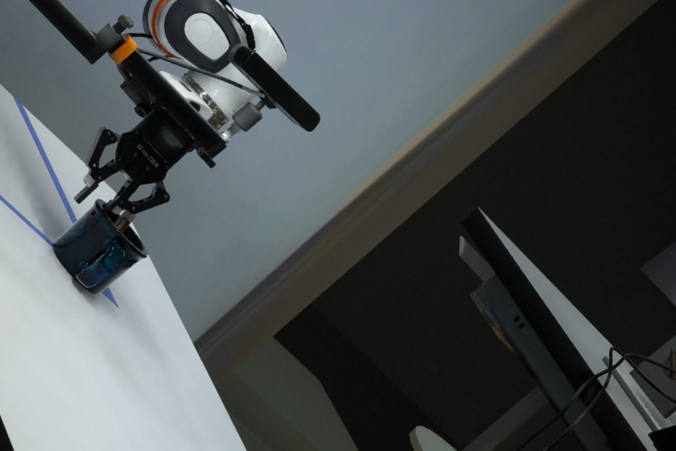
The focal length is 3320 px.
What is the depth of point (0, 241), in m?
4.318
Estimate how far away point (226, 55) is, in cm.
450.6
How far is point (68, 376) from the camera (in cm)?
407.6
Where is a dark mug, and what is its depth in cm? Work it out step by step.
Location: (90, 261)
Opposite edges: (74, 223), (122, 274)
Apparent size = √((122 − 74)² + (274 − 223)²) = 70 px
True size ≈ 9.6 cm
Distance from the camera = focal length × true size / apparent size = 3320 × 9.6 / 70 = 455.3 cm
